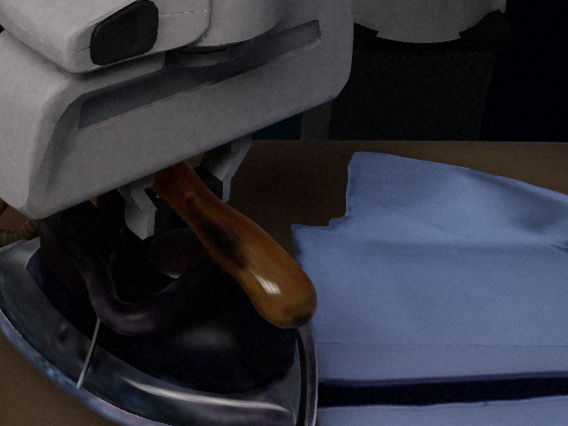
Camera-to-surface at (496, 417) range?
25.4 in
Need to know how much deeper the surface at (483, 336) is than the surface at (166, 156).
6.7 in
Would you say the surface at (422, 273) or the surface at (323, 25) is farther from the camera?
The surface at (422, 273)
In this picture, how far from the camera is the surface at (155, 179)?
22.3 in
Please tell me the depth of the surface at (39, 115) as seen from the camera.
18.0 in
